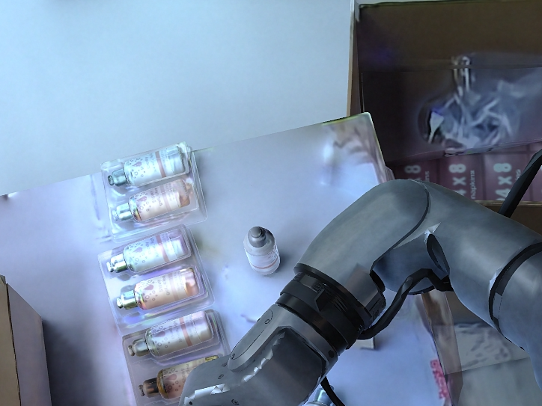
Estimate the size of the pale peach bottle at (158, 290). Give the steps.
Real size ~ 6.0 cm
Edges: (135, 298), (197, 279)
Size in the image = sqrt((197 - 135)**2 + (298 - 279)**2) = 65 px
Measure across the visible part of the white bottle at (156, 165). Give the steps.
Real size ~ 7.8 cm
Edges: (107, 178), (183, 158)
Size in the image = sqrt((183 - 107)**2 + (178 - 158)**2) = 79 px
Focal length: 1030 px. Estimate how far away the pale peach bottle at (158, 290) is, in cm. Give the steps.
Distance from the camera = focal length * real size / size in the image = 1030 * 6.0 / 65 = 95.1 cm
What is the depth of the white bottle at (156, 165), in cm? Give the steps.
Distance from the camera = focal length * real size / size in the image = 1030 * 7.8 / 79 = 101.7 cm
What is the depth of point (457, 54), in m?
1.511
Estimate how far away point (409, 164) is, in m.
1.496
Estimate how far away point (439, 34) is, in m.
1.471
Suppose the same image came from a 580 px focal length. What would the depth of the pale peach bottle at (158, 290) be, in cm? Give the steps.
Distance from the camera = focal length * real size / size in the image = 580 * 6.0 / 65 = 53.5 cm
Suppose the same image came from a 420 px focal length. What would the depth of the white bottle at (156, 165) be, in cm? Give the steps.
Distance from the camera = focal length * real size / size in the image = 420 * 7.8 / 79 = 41.5 cm
